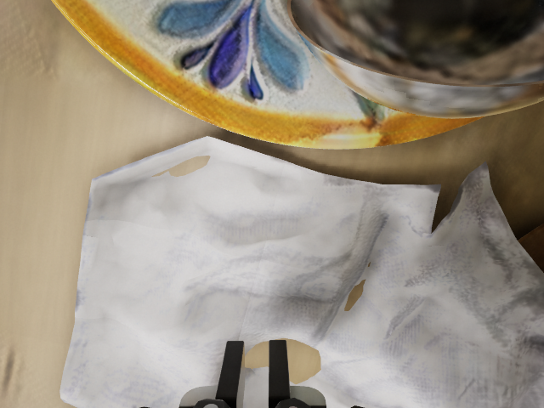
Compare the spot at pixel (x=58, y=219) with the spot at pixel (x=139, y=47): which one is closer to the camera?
the spot at pixel (x=139, y=47)

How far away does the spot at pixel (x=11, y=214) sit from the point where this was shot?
197 mm

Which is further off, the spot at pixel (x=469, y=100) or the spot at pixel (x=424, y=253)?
the spot at pixel (x=424, y=253)

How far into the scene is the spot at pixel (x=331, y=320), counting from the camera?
206 mm

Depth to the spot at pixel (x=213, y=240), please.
188 mm

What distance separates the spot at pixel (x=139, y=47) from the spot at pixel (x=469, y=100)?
119 mm

